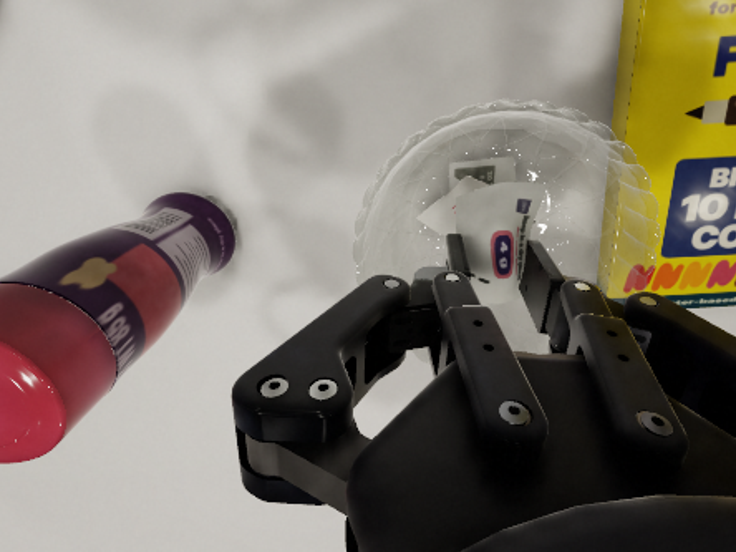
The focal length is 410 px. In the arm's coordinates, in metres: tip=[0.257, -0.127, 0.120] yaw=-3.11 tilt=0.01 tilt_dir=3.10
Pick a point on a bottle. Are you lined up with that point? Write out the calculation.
Bottle: pixel (196, 232)
Where the gripper would land: (478, 225)
Gap right in the picture ≈ -0.135 m
Gap up in the picture ≈ -0.008 m
Picture right, in the arm's axes = (cos(yaw), sin(yaw)) = (cos(-3.11), sin(-3.11)) = (-1.000, -0.032)
Picture up, in the arm's axes = (-sin(yaw), cos(yaw)) = (0.032, -1.000)
Move = gap right · picture right + gap up · picture up = -0.135 · (-1.000, -0.032) + (-0.008) · (0.032, -1.000) = (0.135, 0.012) m
Target = tip + move = (0.257, -0.127) + (0.135, 0.012) = (0.392, -0.115) m
Distance to move = √(0.135² + 0.012²) = 0.136 m
Lined up (within 0.02 m)? 0.136 ≥ 0.02, so no
